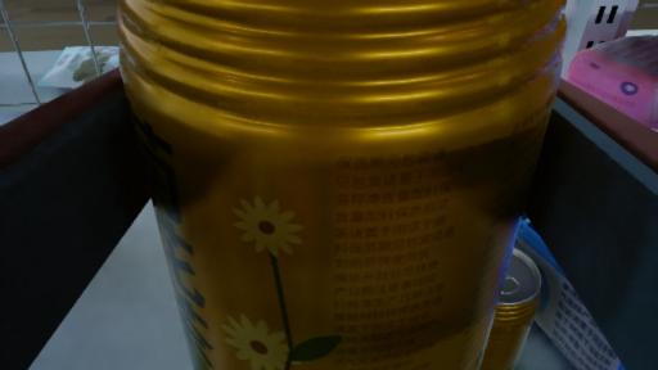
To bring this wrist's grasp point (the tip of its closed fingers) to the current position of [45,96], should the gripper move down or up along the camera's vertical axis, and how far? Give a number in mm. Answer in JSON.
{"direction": "up", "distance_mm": 99}

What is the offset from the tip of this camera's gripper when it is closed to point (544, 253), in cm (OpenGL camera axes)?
(16.1, -6.6, -31.1)

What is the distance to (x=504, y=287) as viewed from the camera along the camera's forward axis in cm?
37.5

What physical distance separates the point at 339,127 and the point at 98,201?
0.037 m

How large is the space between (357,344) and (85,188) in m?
0.042

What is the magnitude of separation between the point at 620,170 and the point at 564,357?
0.423 metres

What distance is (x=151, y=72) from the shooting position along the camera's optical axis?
6.4 cm

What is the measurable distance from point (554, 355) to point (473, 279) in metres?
0.406

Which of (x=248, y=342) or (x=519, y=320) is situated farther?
(x=519, y=320)

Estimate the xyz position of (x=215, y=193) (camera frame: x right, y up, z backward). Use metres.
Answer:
(-0.014, -0.001, -0.067)

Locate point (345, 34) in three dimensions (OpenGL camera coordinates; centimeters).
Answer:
(0.2, 1.5, -5.4)

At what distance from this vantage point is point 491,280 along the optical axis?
0.279 feet

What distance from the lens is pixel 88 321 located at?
45.5 cm

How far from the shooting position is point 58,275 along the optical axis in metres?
0.064

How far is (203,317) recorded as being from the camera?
0.087 metres

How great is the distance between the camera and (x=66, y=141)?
0.216 ft

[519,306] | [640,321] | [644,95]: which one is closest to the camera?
[640,321]

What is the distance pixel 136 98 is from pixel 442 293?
4.8 centimetres

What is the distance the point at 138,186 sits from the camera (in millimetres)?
90

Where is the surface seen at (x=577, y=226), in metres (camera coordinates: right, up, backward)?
(0.033, -0.006, -0.074)

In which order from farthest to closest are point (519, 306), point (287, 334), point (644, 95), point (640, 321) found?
1. point (644, 95)
2. point (519, 306)
3. point (287, 334)
4. point (640, 321)

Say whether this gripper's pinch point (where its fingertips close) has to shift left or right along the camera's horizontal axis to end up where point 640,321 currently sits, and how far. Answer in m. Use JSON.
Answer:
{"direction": "right", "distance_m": 0.031}

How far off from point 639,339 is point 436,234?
0.079 feet

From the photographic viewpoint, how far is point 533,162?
77 mm

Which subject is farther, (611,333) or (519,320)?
(519,320)

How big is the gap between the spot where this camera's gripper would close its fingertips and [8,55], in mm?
829
